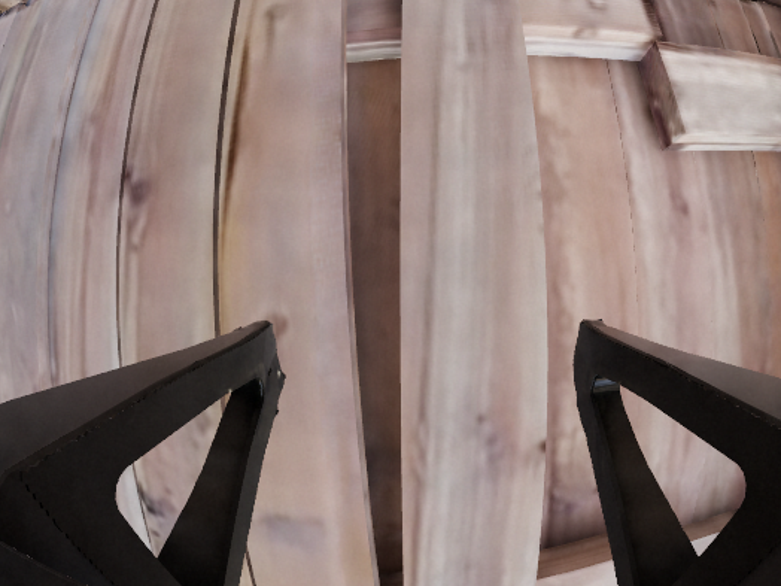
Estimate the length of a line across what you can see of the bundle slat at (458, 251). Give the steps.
Physical size ≈ 5.6 cm
Edges: (401, 251), (545, 251)
Apparent size = 545 − 401 = 144 px
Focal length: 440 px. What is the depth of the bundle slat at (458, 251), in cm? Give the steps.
Distance from the camera = focal length × physical size ÷ apparent size = 440 × 5.6 ÷ 144 = 17.1 cm
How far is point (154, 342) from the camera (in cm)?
16.3
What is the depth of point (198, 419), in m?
0.158
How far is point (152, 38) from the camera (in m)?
0.187
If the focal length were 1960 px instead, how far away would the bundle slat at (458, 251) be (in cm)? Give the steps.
Distance from the camera = focal length × physical size ÷ apparent size = 1960 × 5.6 ÷ 144 = 76.2 cm
